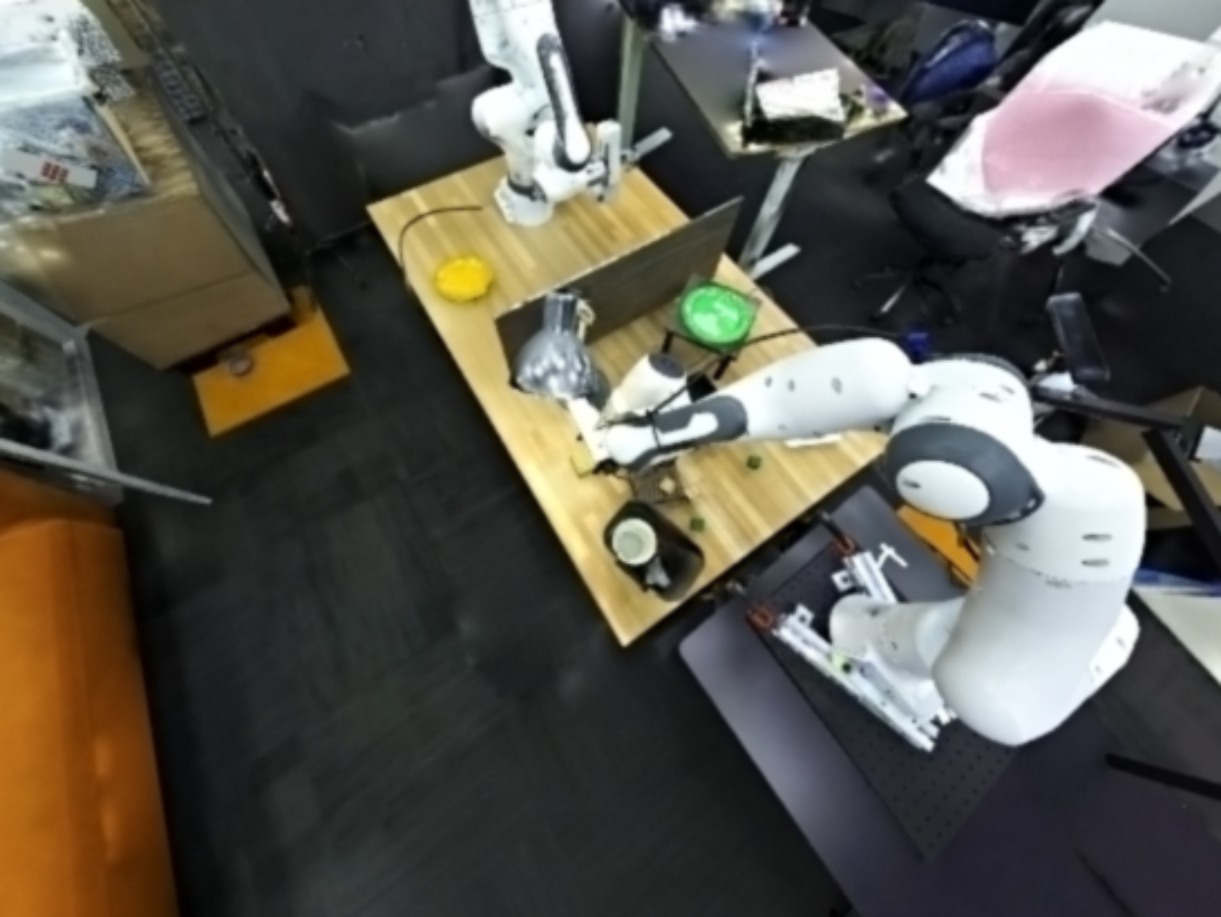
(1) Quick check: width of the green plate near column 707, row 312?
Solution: 0.176 meters
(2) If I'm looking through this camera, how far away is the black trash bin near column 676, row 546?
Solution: 0.928 meters
